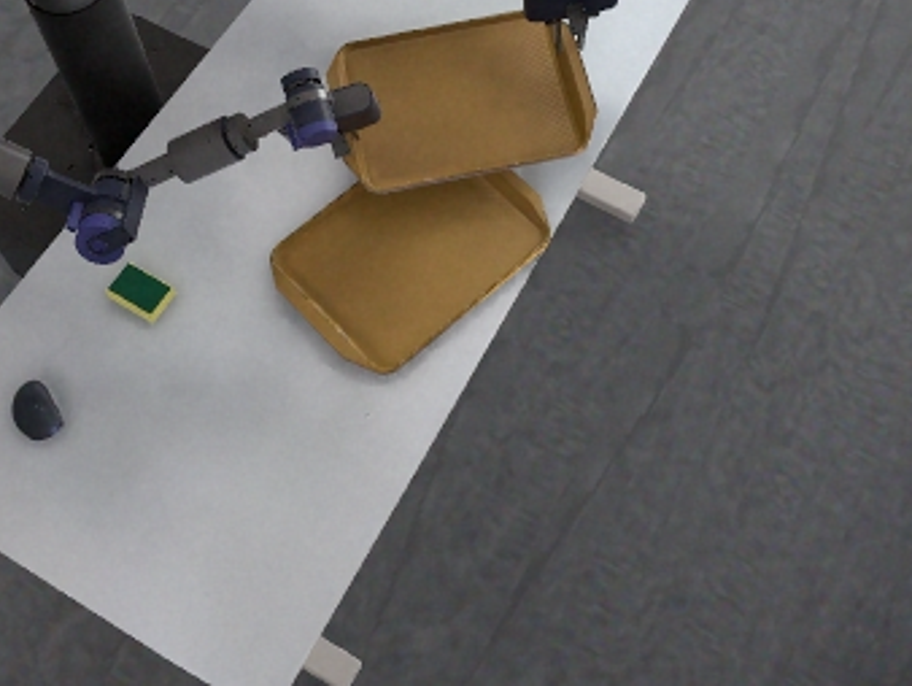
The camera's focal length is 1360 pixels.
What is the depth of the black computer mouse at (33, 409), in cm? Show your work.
True span ≈ 9.7 cm
Endpoints: (20, 386), (49, 437)
Span in the image = √((49 − 20)² + (437 − 386)²) = 59 px
Depth = focal length × true span ÷ span in the image = 1360 × 9.7 ÷ 59 = 223.6 cm
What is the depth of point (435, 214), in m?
2.306
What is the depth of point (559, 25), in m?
2.274
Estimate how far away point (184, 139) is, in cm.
200.4
